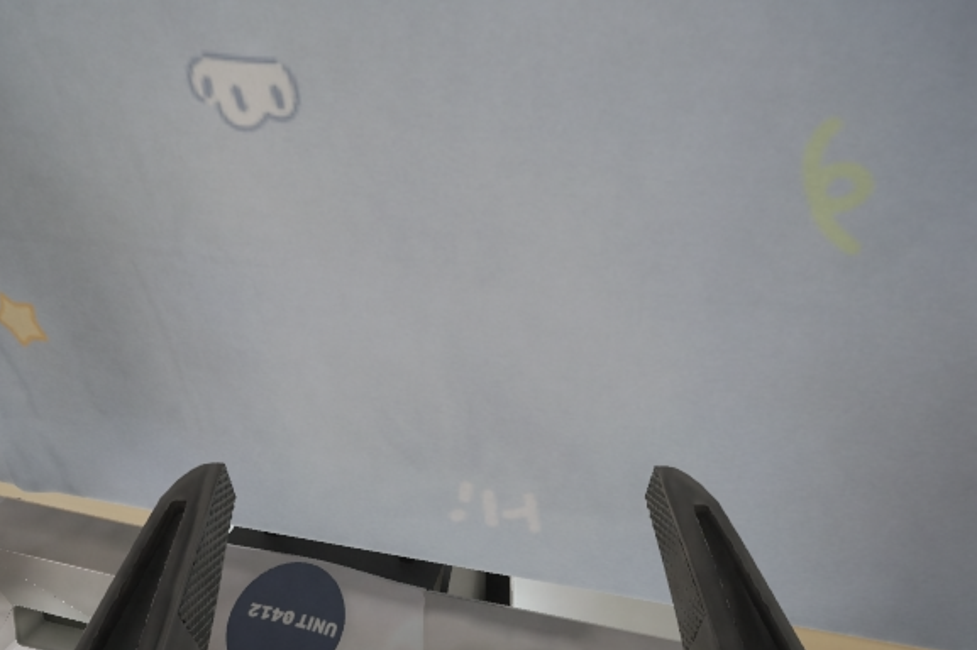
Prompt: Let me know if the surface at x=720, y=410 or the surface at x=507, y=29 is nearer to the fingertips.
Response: surface at x=507, y=29

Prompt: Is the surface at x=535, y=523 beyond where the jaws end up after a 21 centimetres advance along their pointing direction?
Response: no

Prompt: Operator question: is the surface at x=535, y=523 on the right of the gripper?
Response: yes

